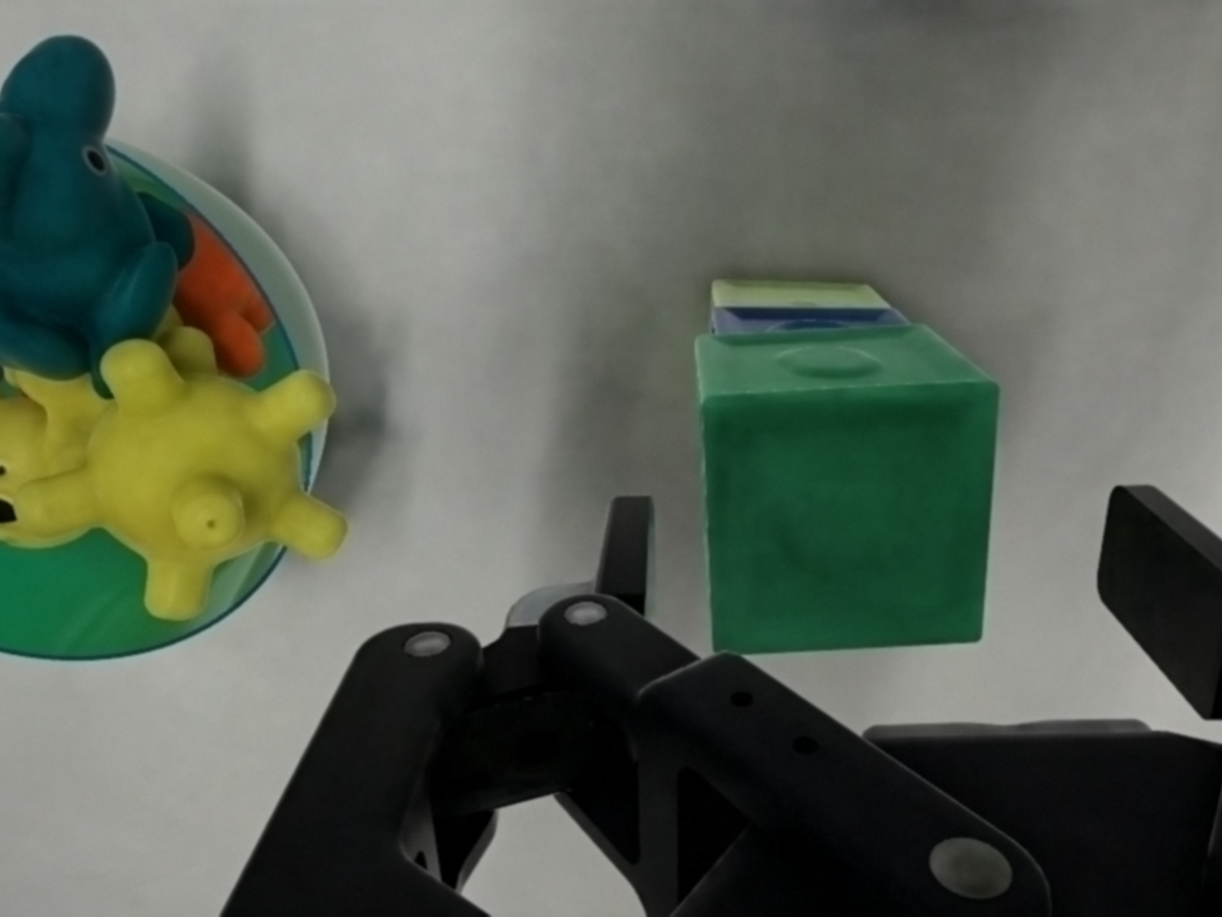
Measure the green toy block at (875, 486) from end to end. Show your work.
Physical size: about 5.4 cm
Edge pixels: (702, 495), (994, 481)
Size in pixels = sqrt((994 - 702)^2 + (495 - 481)^2) = 292 px
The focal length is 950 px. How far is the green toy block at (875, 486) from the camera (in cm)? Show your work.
Distance from the camera = focal length * physical size / size in pixels = 950 * 5.4 / 292 = 17.6 cm
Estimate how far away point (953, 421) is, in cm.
17.1
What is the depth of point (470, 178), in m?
0.307
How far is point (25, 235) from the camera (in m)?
0.199
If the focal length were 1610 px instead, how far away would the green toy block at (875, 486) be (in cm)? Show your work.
Distance from the camera = focal length * physical size / size in pixels = 1610 * 5.4 / 292 = 29.8 cm
